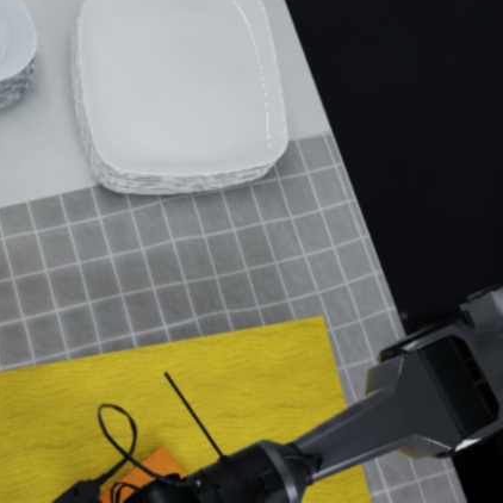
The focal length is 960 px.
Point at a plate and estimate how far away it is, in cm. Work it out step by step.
Pixel: (213, 103)
Endpoints: (81, 87), (280, 73)
Size in the image = √((280 - 81)² + (87 - 73)²) = 199 px
Real size ≈ 23.9 cm
Distance from the camera = focal length · real size / size in the image = 960 · 23.9 / 199 = 115.3 cm
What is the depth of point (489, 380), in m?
0.771
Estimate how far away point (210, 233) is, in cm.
114.3
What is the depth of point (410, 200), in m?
2.051
